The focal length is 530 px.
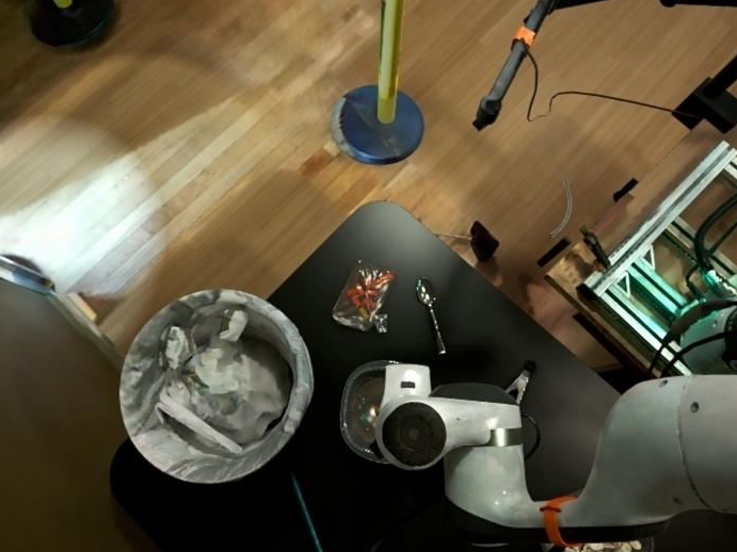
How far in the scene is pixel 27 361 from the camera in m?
1.191

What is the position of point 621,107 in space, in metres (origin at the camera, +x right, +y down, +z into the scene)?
(0.941, -0.629, 1.989)

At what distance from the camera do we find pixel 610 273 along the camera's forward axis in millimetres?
1022

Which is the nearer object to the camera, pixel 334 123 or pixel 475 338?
pixel 475 338

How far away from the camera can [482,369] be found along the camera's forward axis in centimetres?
105.6

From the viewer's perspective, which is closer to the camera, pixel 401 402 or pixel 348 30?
pixel 401 402

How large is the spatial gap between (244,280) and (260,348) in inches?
37.87

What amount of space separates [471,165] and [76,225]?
142.2 cm

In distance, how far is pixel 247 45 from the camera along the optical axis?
2054 millimetres

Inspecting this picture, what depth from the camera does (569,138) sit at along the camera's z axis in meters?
1.957

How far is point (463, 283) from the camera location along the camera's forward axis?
1.099 meters

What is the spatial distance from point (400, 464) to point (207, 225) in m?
1.468

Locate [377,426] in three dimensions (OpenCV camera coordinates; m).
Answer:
(0.010, 0.178, 0.629)

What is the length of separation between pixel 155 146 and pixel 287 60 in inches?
23.45

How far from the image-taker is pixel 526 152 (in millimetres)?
1942

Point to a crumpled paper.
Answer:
[231,374]

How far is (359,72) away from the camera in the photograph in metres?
2.024

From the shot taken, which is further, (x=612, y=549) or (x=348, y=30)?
(x=348, y=30)
